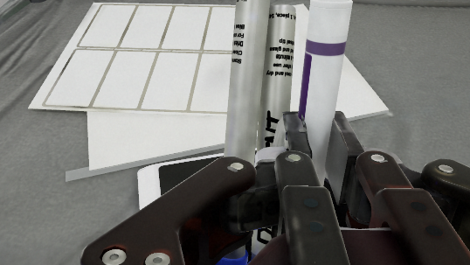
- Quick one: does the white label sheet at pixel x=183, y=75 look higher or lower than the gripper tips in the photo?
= higher
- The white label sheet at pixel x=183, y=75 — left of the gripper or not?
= yes
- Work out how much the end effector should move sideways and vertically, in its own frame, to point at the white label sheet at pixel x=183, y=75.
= 9.2 cm left / 6.1 cm down
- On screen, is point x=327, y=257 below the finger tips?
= yes
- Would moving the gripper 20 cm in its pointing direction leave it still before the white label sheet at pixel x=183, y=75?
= yes
